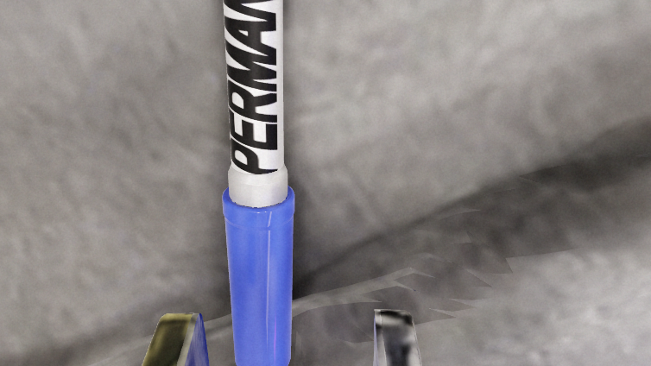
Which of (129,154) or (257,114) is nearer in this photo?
(257,114)

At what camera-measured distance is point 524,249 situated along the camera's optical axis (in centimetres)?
12.1

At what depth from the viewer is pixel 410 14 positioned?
108mm

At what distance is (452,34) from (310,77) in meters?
0.03

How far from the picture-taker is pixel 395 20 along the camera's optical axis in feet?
0.36

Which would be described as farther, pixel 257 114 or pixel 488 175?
pixel 488 175

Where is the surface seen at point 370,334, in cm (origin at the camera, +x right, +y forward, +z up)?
(1.1, 13.8, -3.7)

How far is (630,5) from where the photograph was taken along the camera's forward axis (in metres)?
0.11

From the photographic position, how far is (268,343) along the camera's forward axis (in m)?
0.13

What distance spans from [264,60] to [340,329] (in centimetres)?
7.3

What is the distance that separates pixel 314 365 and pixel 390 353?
0.183 ft

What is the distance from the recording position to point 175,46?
11.3cm

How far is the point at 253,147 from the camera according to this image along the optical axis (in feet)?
0.37

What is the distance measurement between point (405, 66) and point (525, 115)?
0.094 ft

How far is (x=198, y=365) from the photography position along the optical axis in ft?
0.34

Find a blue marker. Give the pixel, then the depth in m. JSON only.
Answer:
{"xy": [263, 56], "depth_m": 0.104}

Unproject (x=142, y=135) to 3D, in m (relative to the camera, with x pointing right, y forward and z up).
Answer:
(-0.041, 0.127, 0.011)
